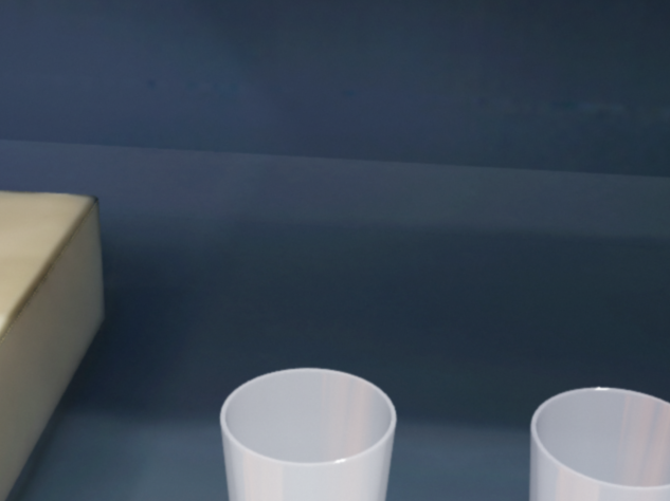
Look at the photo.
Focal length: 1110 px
Quick sanity check: pixel <74, 257> more than 10 inches out from the camera?
A. No
B. Yes
Answer:
B
How far back from the lens is the small clear glass near <278, 488>?
A. 22.9 inches
B. 6.4 inches
C. 3.4 inches
D. 12.1 inches
Answer:
D
Compute the norm of the vector from pixel <83, 240> to the small clear glass near <278, 488>.
A. 4.2 inches
B. 8.0 inches
C. 15.2 inches
D. 28.9 inches
Answer:
B
